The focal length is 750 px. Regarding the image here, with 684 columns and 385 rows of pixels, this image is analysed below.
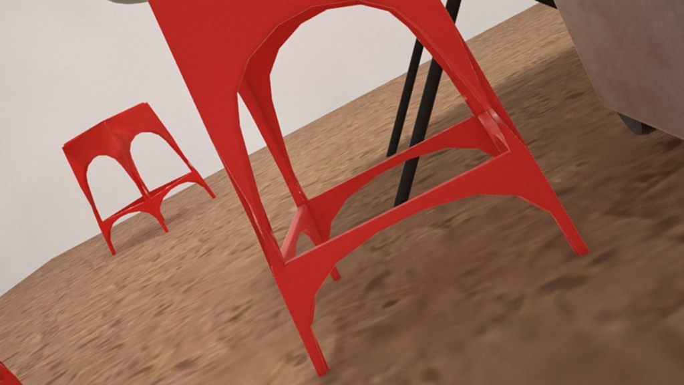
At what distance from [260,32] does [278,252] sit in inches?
9.38

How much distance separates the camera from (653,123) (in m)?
0.829

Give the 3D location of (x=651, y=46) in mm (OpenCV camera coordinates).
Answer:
(293, -138, 707)

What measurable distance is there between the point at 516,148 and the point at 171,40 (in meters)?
0.381

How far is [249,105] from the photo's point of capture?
3.420ft

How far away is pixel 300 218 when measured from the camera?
3.381 feet

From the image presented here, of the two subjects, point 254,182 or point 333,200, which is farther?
point 333,200

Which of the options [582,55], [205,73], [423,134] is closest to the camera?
[205,73]

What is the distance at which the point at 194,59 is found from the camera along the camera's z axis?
791 millimetres

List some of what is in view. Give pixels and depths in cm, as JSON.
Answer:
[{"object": "stool", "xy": [223, 39], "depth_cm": 78.5}]

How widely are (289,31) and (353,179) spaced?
0.231 m

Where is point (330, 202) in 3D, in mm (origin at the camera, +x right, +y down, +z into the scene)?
(-16, 14, 1107)

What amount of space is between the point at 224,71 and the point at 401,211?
9.45 inches

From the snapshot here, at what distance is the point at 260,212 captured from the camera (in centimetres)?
82.0

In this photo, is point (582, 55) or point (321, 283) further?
point (582, 55)

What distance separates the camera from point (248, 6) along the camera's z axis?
2.552 ft

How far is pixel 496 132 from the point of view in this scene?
0.906m

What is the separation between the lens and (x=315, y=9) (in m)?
1.027
